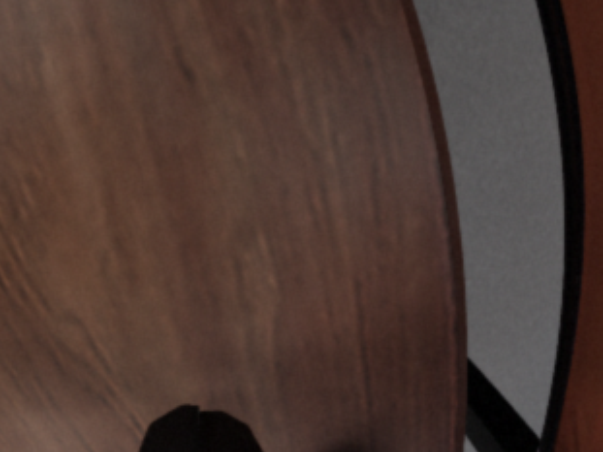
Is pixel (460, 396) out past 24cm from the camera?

no

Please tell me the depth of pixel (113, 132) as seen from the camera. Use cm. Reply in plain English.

Roughly 9.1cm from the viewpoint.

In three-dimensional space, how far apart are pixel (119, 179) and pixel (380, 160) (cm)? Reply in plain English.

About 6.1cm apart.

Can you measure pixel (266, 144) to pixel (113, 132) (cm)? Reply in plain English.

My estimate is 3.4cm.

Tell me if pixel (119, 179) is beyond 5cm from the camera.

yes

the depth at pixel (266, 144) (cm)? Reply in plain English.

Roughly 10.1cm from the viewpoint.

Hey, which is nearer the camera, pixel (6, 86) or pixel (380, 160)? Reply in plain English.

Pixel (6, 86) is nearer the lens.

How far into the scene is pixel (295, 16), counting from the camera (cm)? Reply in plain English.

9.3cm.

